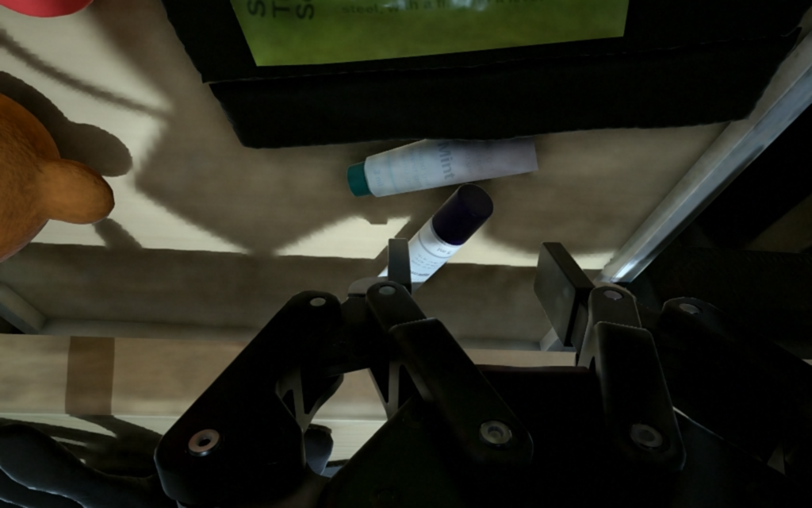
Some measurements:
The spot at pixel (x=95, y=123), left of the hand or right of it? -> Left
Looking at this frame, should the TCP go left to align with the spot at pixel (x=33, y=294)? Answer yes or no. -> Yes
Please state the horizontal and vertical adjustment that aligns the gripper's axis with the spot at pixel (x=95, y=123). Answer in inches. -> 5.4 in to the left / 2.0 in up
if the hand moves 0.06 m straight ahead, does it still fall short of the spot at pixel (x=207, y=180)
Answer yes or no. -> No
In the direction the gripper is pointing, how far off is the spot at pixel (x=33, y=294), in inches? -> Approx. 3.0 in
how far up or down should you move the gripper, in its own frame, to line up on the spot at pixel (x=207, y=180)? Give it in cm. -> 2.5 cm up
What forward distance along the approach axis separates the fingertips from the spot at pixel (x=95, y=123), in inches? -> Approx. 0.4 in
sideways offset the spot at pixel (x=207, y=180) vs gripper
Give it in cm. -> 10.6 cm to the left
